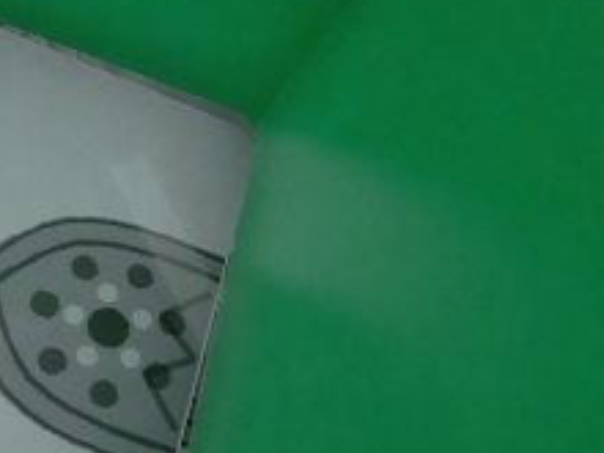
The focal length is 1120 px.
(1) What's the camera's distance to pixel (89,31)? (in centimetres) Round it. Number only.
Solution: 12
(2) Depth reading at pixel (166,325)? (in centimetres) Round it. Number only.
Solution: 11
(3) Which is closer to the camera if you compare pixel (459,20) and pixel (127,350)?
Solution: pixel (459,20)
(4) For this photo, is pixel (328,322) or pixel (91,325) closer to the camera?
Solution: pixel (328,322)
